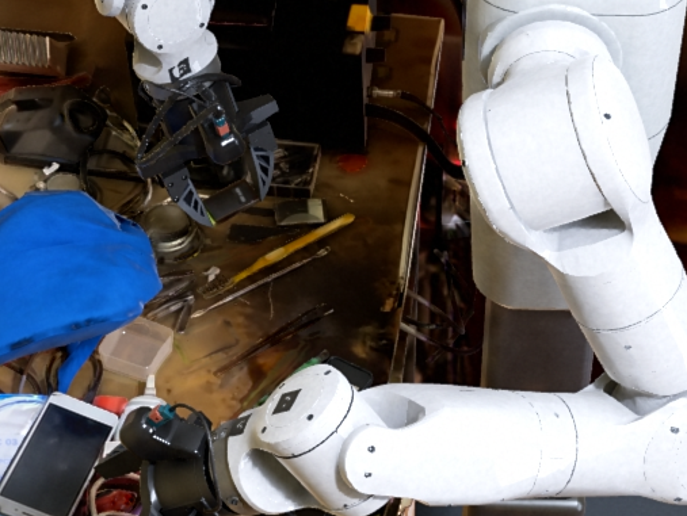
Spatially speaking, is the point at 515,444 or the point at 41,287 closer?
the point at 515,444

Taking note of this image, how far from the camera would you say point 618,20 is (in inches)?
63.97

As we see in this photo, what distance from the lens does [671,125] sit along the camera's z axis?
9.377 ft

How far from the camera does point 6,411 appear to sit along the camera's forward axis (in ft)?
6.735

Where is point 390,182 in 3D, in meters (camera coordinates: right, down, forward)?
(0.051, -0.082, 2.309)

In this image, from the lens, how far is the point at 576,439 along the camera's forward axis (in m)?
1.649

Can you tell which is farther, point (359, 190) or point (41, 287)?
point (359, 190)

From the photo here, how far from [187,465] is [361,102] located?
29.24 inches

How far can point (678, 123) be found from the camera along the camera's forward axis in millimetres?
2855

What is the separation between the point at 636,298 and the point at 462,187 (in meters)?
1.198

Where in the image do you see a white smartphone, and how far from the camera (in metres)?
(41, 490), 1.995 metres

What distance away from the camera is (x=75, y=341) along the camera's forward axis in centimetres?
210.2

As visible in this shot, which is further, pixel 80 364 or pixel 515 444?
pixel 80 364

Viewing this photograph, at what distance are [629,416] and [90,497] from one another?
562 millimetres

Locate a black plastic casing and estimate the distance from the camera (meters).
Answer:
(16,122), 2.303 meters

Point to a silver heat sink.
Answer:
(38, 52)

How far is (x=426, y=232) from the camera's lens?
280.5 centimetres

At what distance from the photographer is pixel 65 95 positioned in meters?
2.322

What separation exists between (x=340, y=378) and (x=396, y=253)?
68.8 centimetres

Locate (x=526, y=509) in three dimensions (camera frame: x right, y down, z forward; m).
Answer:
(0.185, 0.255, 2.159)
